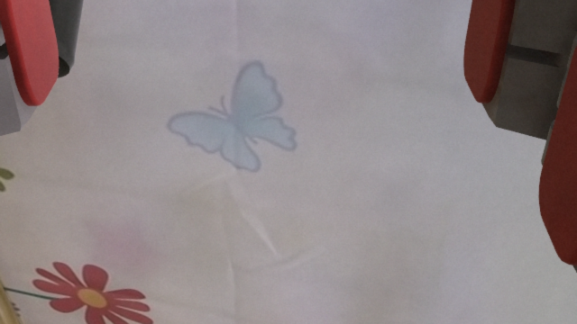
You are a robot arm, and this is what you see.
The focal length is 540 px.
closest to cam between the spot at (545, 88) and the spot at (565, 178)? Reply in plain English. Of the two, the spot at (545, 88) and the spot at (565, 178), the one nearest the camera is the spot at (565, 178).
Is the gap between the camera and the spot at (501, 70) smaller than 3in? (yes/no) no
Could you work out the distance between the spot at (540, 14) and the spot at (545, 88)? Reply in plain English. Going straight from the spot at (540, 14) to the spot at (545, 88) covers 0.6in.
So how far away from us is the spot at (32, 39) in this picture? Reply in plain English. Relative to the camera, the spot at (32, 39) sits at a depth of 4.6in.
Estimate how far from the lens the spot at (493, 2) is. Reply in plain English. As far as I can tell, the spot at (493, 2) is 4.6in from the camera.
